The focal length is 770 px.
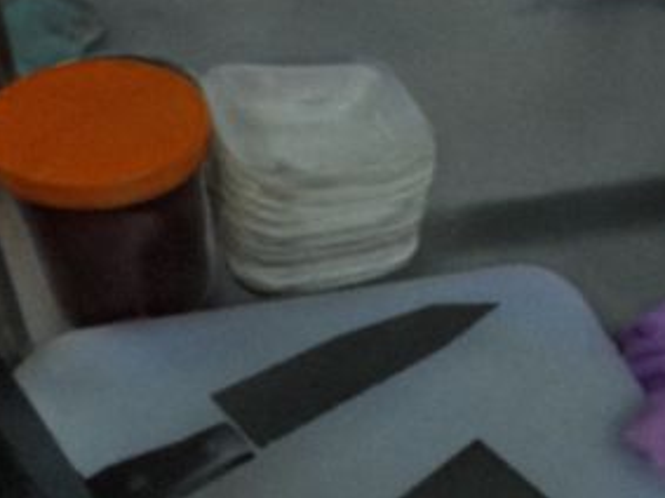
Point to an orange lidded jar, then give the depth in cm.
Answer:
(170, 243), 50.4 cm

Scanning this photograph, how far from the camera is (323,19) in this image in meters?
0.93

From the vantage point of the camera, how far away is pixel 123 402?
47.8cm

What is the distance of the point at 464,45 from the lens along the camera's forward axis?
89.5 centimetres

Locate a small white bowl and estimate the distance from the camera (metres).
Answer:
(287,102), 0.590 metres

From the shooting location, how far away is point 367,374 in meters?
0.45

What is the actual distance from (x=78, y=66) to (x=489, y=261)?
344 millimetres

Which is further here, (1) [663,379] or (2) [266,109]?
(2) [266,109]

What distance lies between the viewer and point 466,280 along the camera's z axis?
0.57 m

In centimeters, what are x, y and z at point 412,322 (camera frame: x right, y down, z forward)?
(5.0, 4.7, 48.8)

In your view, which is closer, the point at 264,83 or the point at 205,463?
the point at 205,463

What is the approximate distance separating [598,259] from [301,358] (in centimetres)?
29.9

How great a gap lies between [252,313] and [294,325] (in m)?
0.03

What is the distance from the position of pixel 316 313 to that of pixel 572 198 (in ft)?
0.94

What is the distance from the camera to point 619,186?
0.71m

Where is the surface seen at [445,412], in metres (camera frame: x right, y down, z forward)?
(0.071, 0.103, 0.484)

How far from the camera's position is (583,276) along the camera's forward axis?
618 mm

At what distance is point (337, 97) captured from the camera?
0.60m
